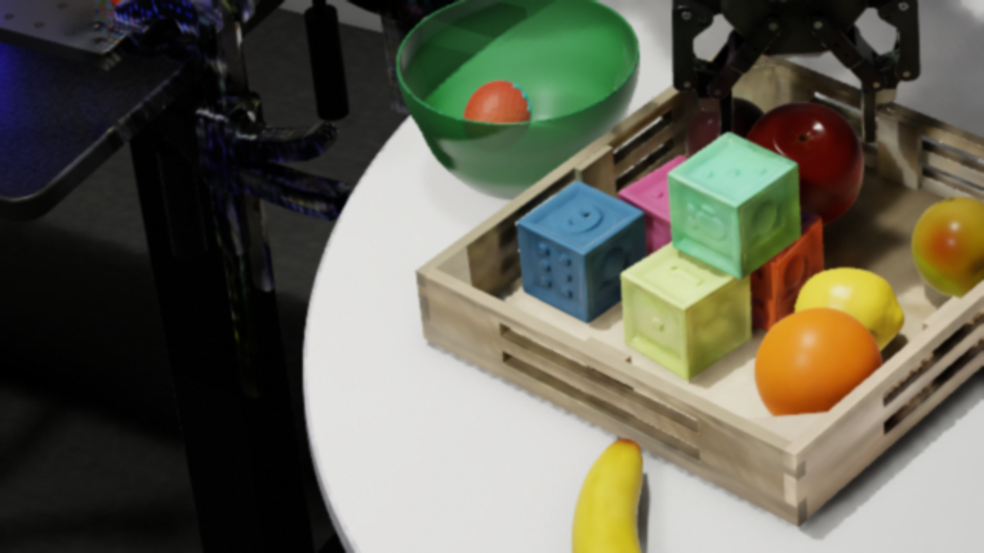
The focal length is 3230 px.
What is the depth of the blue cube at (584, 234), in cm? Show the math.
True size ≈ 7.5 cm
Edge pixels: (549, 305), (605, 193)
Size in pixels = √((605 - 549)² + (305 - 193)²) = 125 px
Distance = focal length · true size / size in pixels = 3230 · 7.5 / 125 = 193.8 cm
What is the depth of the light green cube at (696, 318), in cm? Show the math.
True size ≈ 8.3 cm
Edge pixels: (621, 288), (749, 340)
Size in pixels = √((749 - 621)² + (340 - 288)²) = 138 px
Distance = focal length · true size / size in pixels = 3230 · 8.3 / 138 = 194.3 cm
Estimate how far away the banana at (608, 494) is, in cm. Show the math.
True size ≈ 3.3 cm
Edge pixels: (578, 494), (639, 496)
Size in pixels = √((639 - 578)² + (496 - 494)²) = 61 px
Distance = focal length · true size / size in pixels = 3230 · 3.3 / 61 = 174.7 cm
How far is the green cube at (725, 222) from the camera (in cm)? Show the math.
True size ≈ 7.5 cm
Edge pixels: (706, 264), (762, 146)
Size in pixels = √((762 - 706)² + (264 - 146)²) = 131 px
Distance = focal length · true size / size in pixels = 3230 · 7.5 / 131 = 184.9 cm
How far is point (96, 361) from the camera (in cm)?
314.9
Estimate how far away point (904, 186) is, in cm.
199.4
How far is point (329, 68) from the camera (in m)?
2.33
